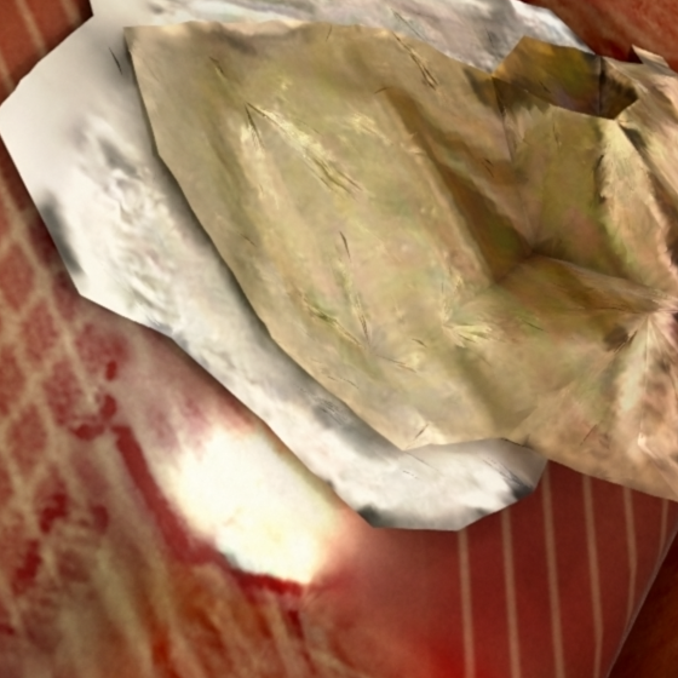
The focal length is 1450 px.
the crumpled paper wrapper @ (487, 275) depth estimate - 460 mm
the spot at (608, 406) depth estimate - 428 mm
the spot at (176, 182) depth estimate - 417 mm
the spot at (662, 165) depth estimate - 476 mm
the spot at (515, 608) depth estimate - 462 mm
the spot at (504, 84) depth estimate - 482 mm
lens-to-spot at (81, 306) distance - 410 mm
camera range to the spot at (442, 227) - 454 mm
